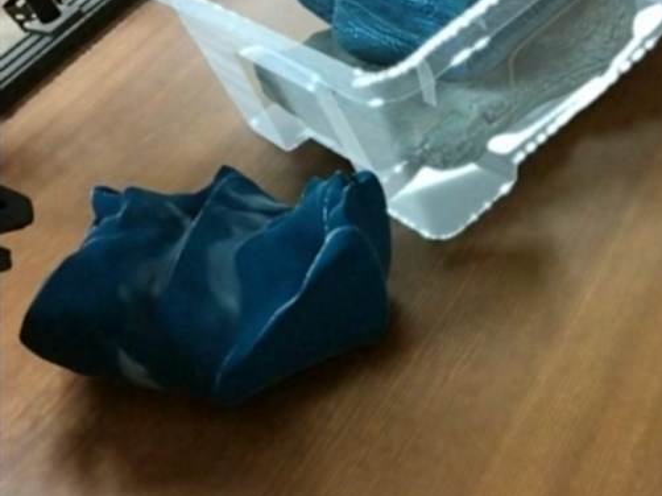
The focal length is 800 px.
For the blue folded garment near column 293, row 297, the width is 5.1 in.
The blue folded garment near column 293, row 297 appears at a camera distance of 16.7 in.
